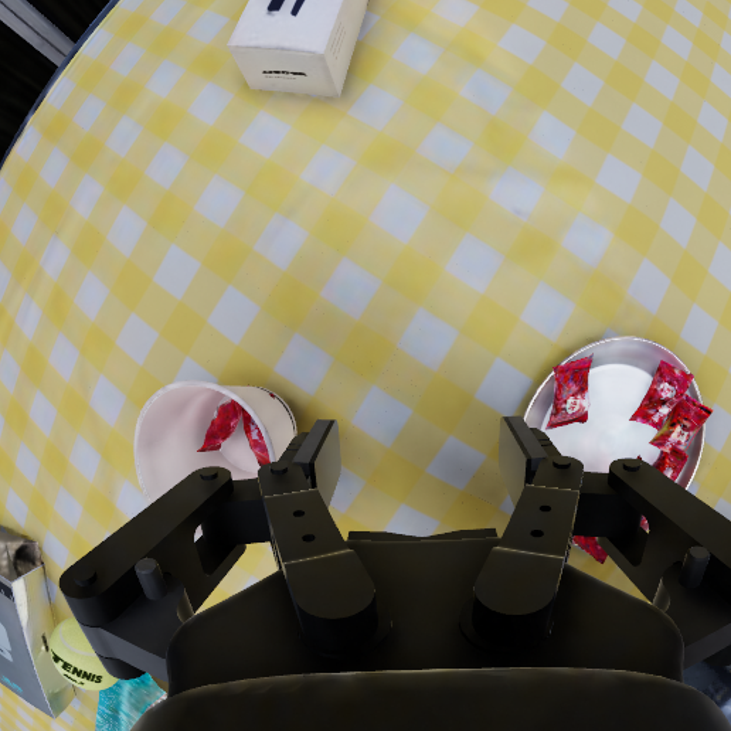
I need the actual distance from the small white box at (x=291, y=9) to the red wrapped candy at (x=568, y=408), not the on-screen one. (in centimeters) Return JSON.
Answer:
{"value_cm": 29.6}
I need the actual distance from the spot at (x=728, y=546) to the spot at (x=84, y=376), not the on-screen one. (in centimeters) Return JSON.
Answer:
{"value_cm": 35.7}
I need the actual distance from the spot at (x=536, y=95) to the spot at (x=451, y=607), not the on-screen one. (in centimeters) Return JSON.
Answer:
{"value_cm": 30.2}
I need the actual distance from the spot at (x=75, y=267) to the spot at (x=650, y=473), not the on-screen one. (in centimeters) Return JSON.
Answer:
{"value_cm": 35.9}
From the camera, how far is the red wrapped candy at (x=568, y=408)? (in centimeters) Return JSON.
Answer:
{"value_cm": 24.0}
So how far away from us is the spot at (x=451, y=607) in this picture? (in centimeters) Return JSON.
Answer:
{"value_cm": 6.5}
